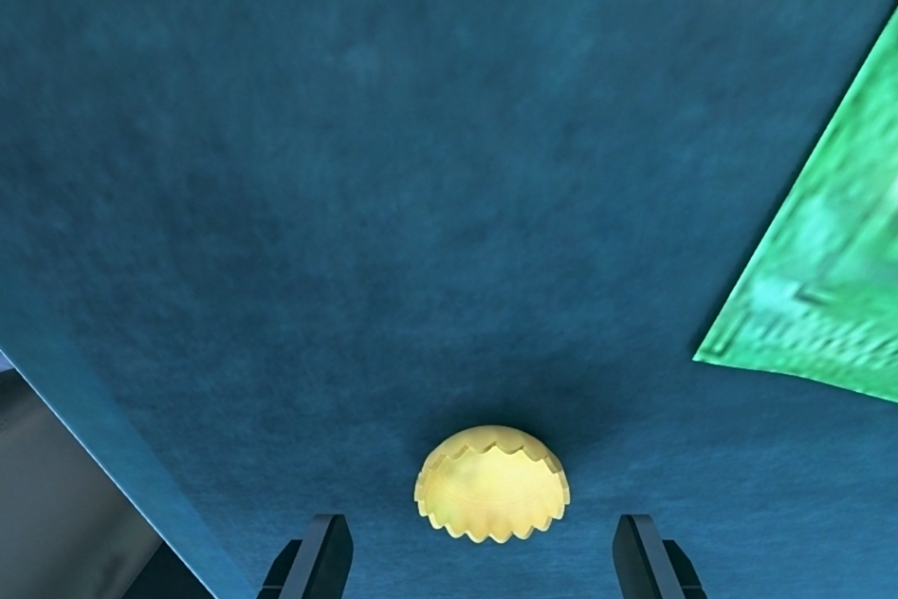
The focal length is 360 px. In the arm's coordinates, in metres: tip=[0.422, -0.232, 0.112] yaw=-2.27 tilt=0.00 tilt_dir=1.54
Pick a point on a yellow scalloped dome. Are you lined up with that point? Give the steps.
Yellow scalloped dome: at (517, 483)
Going straight down, the gripper lands at: (483, 452)
Offset right in the picture ≈ 0.012 m
Offset up in the picture ≈ -0.012 m
Picture right, in the arm's axes = (cos(yaw), sin(yaw)) = (cos(-2.27), sin(-2.27)) = (-0.644, -0.765)
Picture up, in the arm's axes = (-sin(yaw), cos(yaw)) = (0.765, -0.644)
Move = offset right × picture right + offset up × picture up = 0.012 × (-0.644, -0.765) + (-0.012) × (0.765, -0.644) = (-0.017, -0.001) m
New position = tip + move = (0.422, -0.232) + (-0.017, -0.001) = (0.405, -0.233) m
Length of the move = √((-0.017)² + (-0.001)²) = 0.017 m
Lined up (within 0.02 m)? 0.017 < 0.02, so yes
